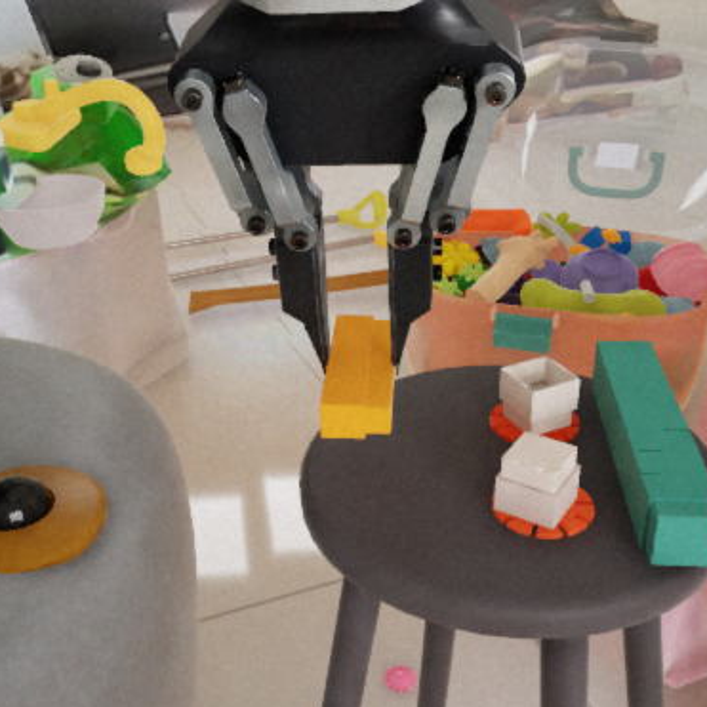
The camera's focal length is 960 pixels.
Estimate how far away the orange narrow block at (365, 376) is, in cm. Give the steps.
True size ≈ 2.3 cm
Edges: (325, 376), (393, 376)
Size in the image = 393 - 325 = 68 px
Distance = focal length · true size / size in the image = 960 · 2.3 / 68 = 32.5 cm
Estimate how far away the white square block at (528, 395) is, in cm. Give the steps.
True size ≈ 2.9 cm
Edges: (499, 395), (579, 395)
Size in the image = 579 - 499 = 80 px
Distance = focal length · true size / size in the image = 960 · 2.9 / 80 = 34.8 cm
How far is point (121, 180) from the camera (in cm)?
118.3
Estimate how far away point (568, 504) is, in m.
0.315
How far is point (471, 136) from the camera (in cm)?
24.9
